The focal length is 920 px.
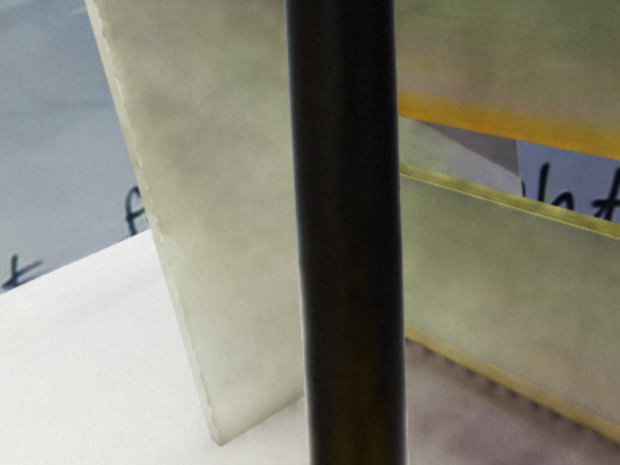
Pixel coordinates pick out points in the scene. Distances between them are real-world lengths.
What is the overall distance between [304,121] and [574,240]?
370 millimetres

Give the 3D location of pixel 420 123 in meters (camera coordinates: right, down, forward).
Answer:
(0.066, -0.065, 0.549)

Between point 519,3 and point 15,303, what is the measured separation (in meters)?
0.510

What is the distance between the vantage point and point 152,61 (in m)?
0.435

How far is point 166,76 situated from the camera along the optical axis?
44.1 cm

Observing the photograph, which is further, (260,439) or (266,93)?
(260,439)

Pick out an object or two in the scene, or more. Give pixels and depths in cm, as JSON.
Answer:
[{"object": "plain black calligraphy brush", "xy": [362, 265], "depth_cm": 7.9}]

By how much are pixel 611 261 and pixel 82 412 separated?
33.9 cm

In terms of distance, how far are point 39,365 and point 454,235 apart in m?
0.316

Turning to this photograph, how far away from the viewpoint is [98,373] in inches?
24.26

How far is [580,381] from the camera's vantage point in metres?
0.465

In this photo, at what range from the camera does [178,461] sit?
516mm

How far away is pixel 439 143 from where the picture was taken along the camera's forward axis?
562mm

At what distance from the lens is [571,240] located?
42.9 centimetres

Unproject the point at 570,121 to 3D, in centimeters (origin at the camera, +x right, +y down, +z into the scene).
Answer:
(10.5, -4.5, 37.4)

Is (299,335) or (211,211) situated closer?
(211,211)

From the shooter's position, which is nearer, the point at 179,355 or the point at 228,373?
the point at 228,373

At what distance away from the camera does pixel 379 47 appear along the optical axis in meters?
0.077
